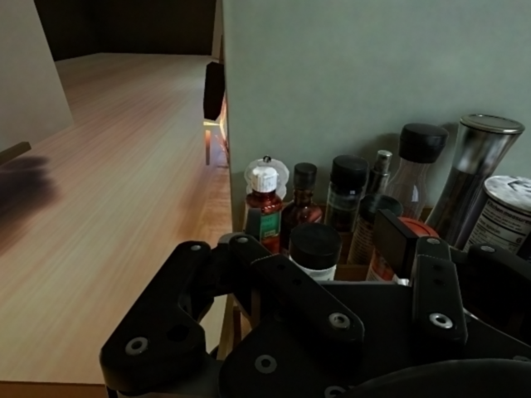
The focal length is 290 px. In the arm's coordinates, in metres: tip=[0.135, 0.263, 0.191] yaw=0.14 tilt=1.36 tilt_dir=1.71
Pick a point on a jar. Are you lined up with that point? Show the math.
Jar: pixel (341, 186)
Spot straight below the gripper: (293, 379)
Offset right in the picture ≈ 0.071 m
Offset up in the picture ≈ 0.178 m
Picture right, in the arm's axes = (cos(yaw), sin(yaw)) = (cos(0.14), sin(0.14)) = (0.990, 0.140)
Picture up, in the arm's axes = (-sin(yaw), cos(yaw)) = (-0.140, 0.990)
Move = offset right × picture right + offset up × picture up = 0.071 × (0.990, 0.140) + 0.178 × (-0.140, 0.990) = (0.045, 0.186) m
Target = tip + move = (0.135, 0.263) + (0.045, 0.186) = (0.180, 0.449) m
Distance to move = √(0.045² + 0.186²) = 0.191 m
Lined up (within 0.02 m)? 0.191 ≥ 0.02, so no
